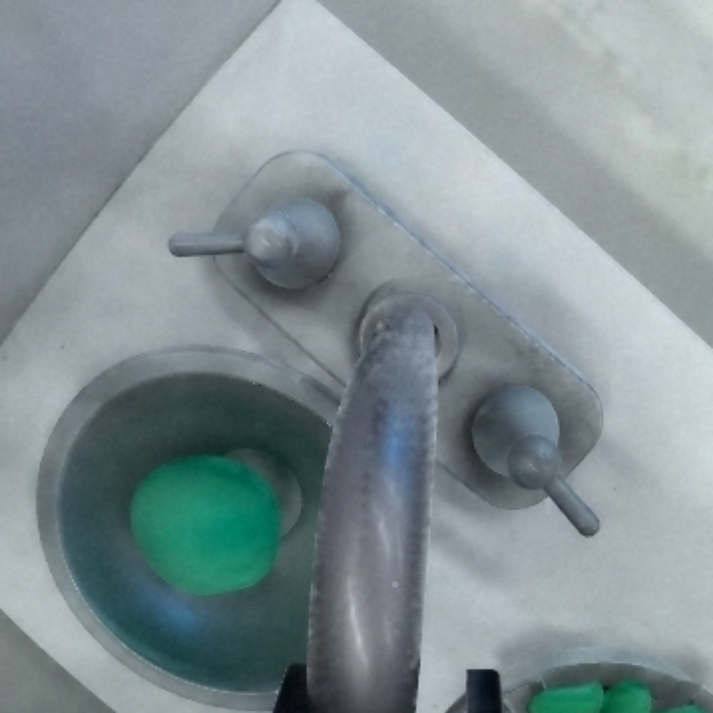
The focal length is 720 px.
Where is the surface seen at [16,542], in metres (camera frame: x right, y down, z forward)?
(-0.153, 0.090, 0.300)

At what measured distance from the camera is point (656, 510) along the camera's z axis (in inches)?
10.61

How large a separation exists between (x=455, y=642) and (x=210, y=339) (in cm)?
15.7

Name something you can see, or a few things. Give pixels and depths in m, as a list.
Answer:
- tap knob [291, 236]: 0.201 m
- green round toy [180, 534]: 0.296 m
- grey tap spout [375, 540]: 0.113 m

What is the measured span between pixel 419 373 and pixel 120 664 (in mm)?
246

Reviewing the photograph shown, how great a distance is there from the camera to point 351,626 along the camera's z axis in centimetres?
11.1

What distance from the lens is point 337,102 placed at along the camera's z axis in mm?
257

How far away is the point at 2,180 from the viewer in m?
0.196

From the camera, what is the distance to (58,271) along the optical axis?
278 mm

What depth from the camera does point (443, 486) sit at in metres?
0.275

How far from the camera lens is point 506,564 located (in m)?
0.278

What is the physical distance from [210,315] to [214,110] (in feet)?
0.257

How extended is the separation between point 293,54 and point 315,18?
0.016 metres

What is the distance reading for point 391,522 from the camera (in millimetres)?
115

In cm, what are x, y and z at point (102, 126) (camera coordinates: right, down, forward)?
(-8.6, -7.3, 22.3)

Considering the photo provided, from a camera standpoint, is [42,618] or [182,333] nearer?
[182,333]

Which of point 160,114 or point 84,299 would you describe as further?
point 84,299

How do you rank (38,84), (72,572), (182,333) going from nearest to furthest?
(38,84) < (182,333) < (72,572)
